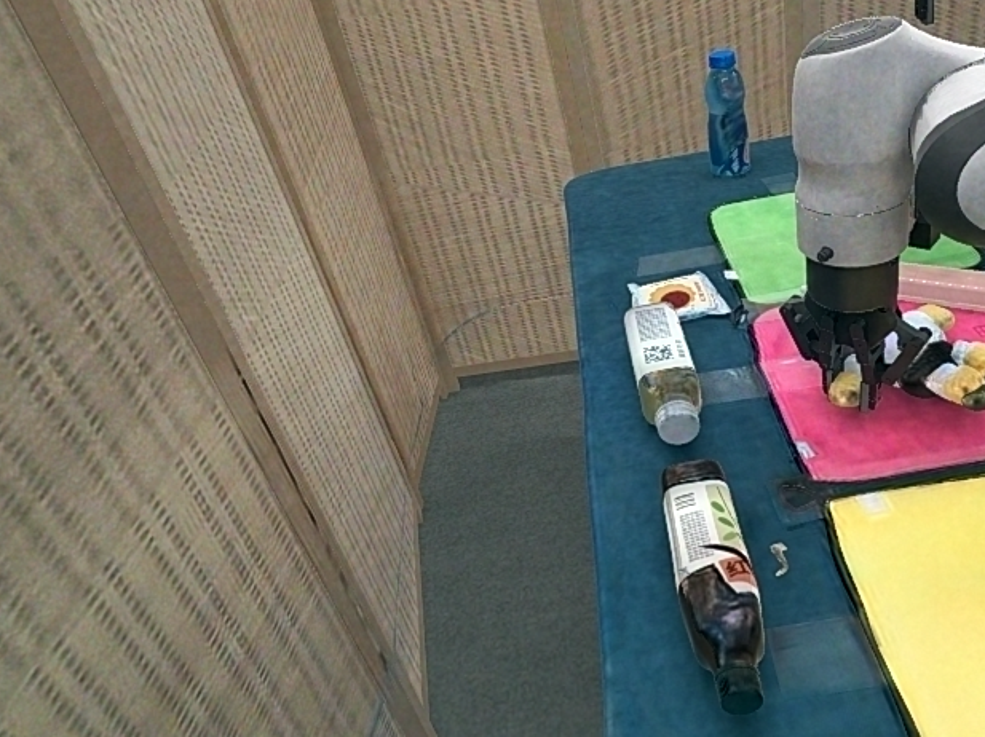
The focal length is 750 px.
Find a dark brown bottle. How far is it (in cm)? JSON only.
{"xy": [708, 563], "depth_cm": 53.9}
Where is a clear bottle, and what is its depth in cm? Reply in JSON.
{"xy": [666, 346], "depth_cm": 76.9}
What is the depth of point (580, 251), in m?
1.113
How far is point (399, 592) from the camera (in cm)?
130.4
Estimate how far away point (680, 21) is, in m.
1.605
